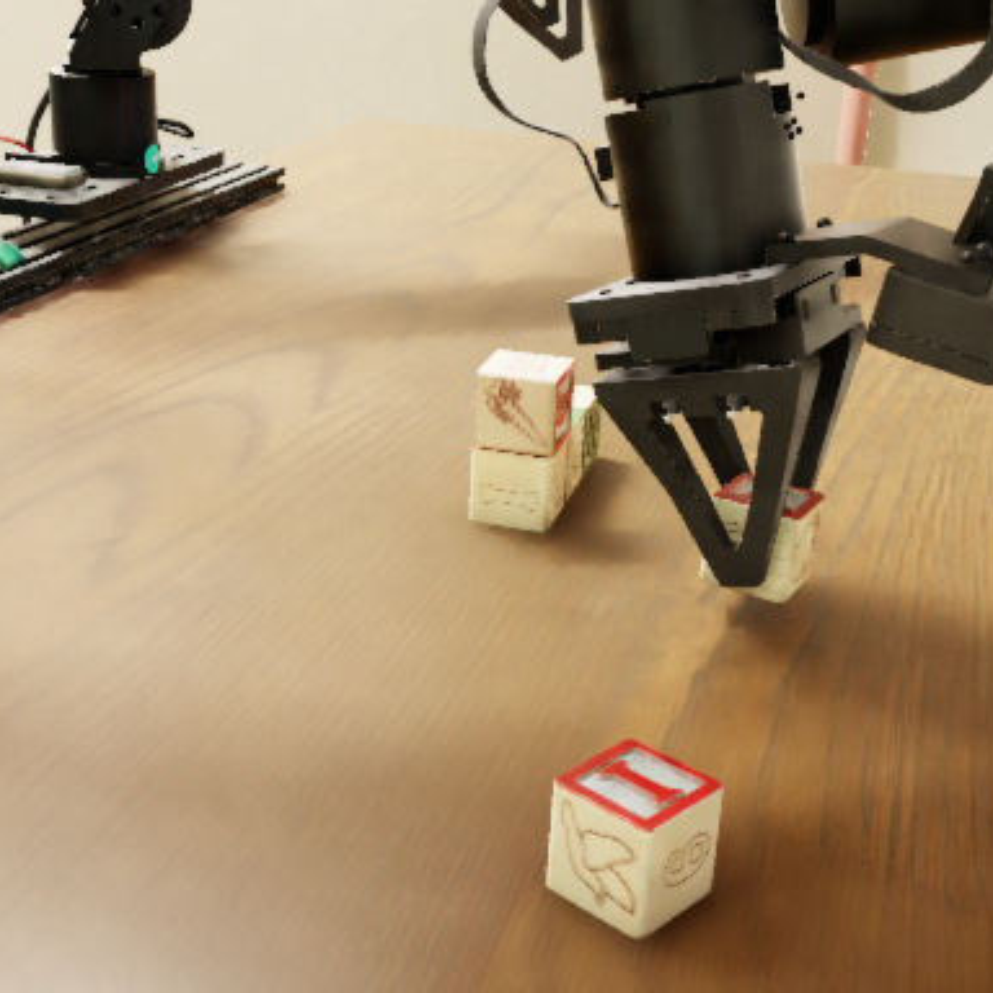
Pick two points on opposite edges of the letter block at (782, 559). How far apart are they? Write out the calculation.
True size: about 4.1 cm
Edge pixels: (760, 597), (822, 494)
Apparent size = sqrt((822 - 760)^2 + (597 - 494)^2) = 120 px
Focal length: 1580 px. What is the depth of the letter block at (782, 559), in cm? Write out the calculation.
Distance from the camera = focal length * true size / apparent size = 1580 * 4.1 / 120 = 54.0 cm
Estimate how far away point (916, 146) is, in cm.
157.0
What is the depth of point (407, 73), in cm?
168.1
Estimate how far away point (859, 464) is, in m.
0.673
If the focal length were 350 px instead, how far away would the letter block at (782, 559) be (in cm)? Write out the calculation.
Distance from the camera = focal length * true size / apparent size = 350 * 4.1 / 120 = 12.0 cm
